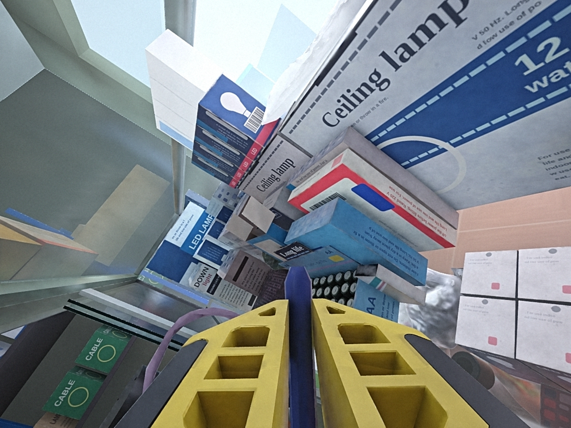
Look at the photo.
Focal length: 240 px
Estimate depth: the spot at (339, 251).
8.9 inches
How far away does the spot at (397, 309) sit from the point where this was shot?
9.1 inches
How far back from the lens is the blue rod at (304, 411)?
3.1 inches
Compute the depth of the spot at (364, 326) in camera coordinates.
2.7 inches
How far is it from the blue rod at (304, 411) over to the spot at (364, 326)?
1.6 inches
